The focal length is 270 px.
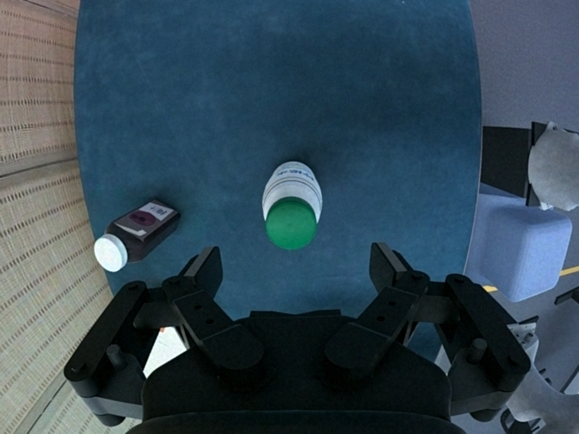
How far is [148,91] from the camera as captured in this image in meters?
0.350

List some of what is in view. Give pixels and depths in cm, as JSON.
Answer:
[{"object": "dark brown bottle", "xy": [139, 226], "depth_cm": 31.5}, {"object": "green cap", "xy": [282, 228], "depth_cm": 20.9}]

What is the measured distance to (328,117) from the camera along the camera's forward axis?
1.185 feet

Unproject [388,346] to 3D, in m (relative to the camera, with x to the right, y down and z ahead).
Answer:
(0.027, 0.035, 0.063)

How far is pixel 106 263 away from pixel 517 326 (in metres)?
0.875

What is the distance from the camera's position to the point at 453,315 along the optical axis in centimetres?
9.2

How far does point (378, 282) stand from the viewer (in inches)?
5.07

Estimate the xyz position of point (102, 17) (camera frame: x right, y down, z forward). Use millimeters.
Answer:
(-340, -363, 300)

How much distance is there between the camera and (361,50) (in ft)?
1.073

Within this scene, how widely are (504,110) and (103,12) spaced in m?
1.629

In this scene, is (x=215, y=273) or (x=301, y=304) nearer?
(x=215, y=273)

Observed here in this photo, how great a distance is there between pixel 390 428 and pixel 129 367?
0.078m

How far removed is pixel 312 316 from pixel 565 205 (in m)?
0.559

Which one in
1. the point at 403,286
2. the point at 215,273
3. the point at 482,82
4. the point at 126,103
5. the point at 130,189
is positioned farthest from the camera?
the point at 482,82

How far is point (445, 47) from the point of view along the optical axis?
0.314 metres

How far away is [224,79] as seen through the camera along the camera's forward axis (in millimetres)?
346

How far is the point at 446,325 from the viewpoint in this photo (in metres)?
0.094
